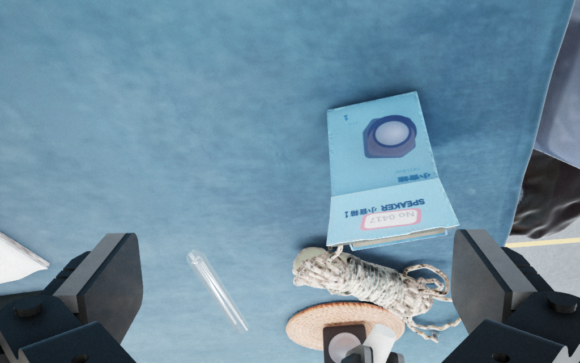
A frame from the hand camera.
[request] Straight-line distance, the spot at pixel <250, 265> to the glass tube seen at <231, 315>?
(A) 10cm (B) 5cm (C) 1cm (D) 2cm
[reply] (A)
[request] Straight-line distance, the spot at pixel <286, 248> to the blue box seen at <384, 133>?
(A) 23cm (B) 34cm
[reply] (A)
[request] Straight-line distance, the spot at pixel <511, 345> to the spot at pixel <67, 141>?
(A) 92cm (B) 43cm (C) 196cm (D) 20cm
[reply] (B)
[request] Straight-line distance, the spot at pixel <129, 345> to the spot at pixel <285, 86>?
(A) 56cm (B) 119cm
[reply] (A)
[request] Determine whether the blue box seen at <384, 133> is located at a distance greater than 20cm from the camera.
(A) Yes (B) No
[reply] (A)
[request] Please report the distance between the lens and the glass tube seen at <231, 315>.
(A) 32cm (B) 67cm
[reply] (B)
